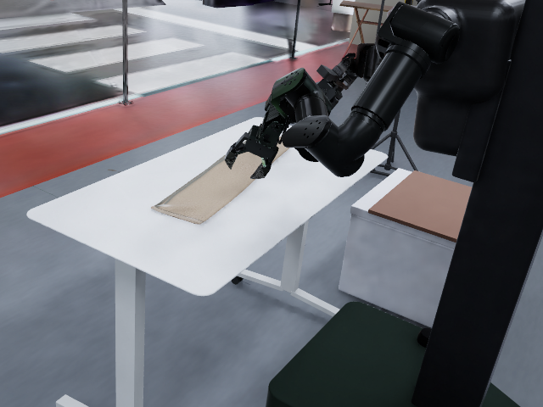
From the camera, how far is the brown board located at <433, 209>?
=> approximately 2.60 m
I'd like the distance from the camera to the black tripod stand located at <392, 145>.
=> approximately 3.91 m
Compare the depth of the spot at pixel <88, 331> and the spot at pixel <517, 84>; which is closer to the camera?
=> the spot at pixel <517, 84>
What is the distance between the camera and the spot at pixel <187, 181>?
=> approximately 1.85 m
